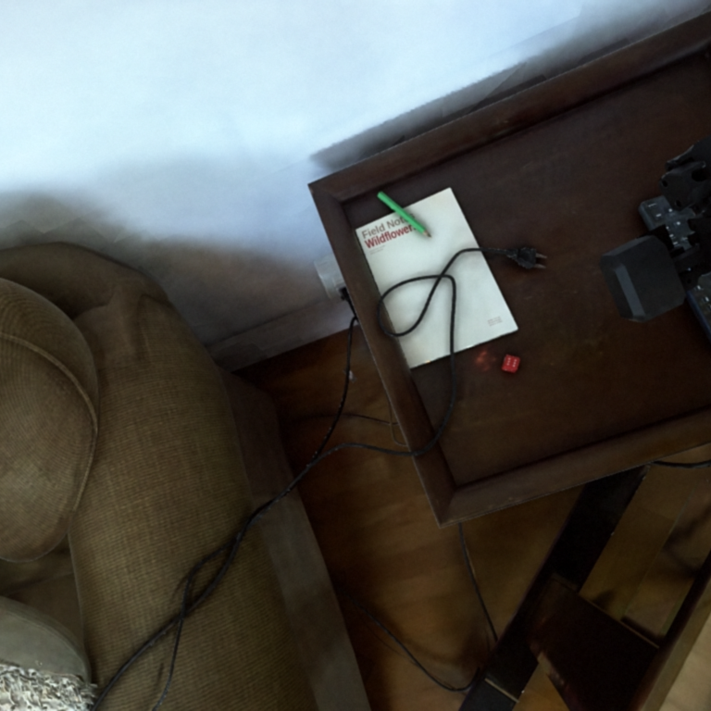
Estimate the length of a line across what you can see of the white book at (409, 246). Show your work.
True size: about 12.3 cm
Endpoints: (368, 265), (466, 221)
Size in pixels = sqrt((466 - 368)^2 + (265 - 221)^2) = 107 px
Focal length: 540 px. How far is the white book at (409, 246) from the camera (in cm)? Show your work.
Depth = focal length * true size / size in pixels = 540 * 12.3 / 107 = 62.1 cm
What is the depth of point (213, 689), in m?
0.541
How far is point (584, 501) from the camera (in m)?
1.014
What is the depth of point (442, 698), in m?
1.102
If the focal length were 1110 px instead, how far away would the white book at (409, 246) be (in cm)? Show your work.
Depth = focal length * true size / size in pixels = 1110 * 12.3 / 107 = 127.6 cm
